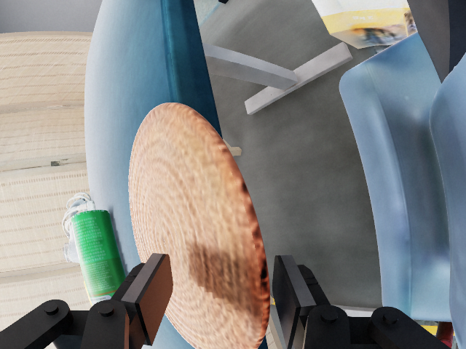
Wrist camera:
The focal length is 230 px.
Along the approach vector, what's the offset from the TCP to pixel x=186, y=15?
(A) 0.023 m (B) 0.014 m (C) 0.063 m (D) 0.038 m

(C)

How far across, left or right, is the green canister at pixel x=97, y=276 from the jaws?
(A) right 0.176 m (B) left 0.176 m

(B)

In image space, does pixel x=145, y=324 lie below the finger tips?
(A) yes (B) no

(A)

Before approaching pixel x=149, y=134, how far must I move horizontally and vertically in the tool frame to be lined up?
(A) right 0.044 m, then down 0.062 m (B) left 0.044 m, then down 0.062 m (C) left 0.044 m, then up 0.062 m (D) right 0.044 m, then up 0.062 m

(C)

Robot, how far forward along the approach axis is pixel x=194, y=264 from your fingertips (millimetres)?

8 mm

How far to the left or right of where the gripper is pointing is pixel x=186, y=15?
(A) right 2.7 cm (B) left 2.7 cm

(B)

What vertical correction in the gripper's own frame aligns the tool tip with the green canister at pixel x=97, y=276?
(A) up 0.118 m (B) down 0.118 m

(B)

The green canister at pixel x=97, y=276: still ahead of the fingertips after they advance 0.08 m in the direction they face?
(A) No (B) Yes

(B)

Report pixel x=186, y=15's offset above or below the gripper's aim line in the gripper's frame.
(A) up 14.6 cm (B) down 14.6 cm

(A)

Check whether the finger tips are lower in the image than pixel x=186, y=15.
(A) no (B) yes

(B)

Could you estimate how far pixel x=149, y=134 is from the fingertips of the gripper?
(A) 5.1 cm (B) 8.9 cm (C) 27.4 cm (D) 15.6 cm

(B)

